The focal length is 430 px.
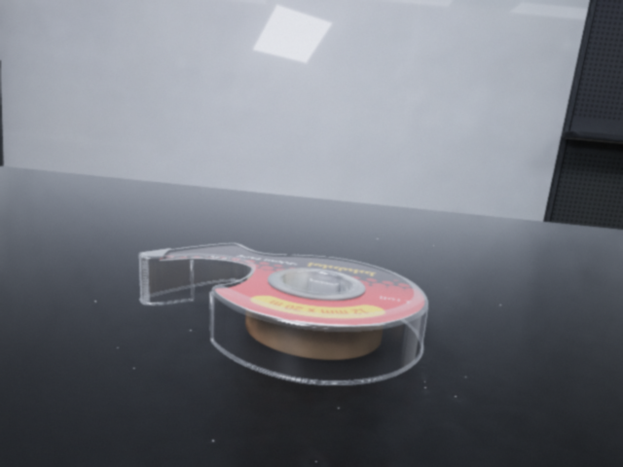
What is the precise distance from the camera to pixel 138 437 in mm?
82

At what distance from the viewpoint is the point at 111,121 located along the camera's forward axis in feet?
3.03

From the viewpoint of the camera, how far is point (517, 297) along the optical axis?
0.20 metres

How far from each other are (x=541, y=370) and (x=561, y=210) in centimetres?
91.9

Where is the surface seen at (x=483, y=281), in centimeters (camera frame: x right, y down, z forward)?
(8.7, 2.4, 21.8)

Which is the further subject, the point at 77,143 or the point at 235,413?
the point at 77,143

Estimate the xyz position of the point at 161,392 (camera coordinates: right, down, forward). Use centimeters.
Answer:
(-3.4, 3.6, 9.7)

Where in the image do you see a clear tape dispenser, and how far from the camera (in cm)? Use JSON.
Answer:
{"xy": [293, 309], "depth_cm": 10.8}

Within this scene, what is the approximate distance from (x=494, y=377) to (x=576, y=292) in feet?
0.42

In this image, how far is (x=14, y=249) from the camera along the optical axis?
191 mm

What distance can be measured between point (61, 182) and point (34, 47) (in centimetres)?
67.8

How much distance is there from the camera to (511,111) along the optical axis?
0.89 m

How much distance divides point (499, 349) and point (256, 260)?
86 mm

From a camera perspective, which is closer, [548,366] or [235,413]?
[235,413]

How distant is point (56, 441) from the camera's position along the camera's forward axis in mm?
79

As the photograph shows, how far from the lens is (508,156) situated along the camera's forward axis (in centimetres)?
90.2

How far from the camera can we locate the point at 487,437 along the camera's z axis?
9.3 cm
